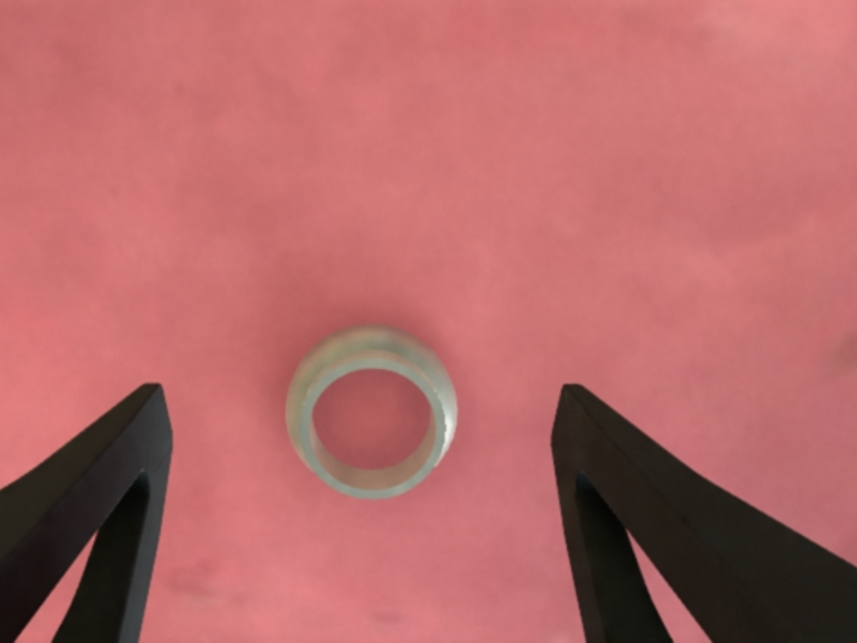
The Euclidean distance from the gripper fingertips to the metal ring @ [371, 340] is 3 cm.
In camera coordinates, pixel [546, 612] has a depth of 17 cm.
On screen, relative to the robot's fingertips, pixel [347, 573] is lower.
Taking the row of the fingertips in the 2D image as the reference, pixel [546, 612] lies below it.
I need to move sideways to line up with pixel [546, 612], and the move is 4 cm right.
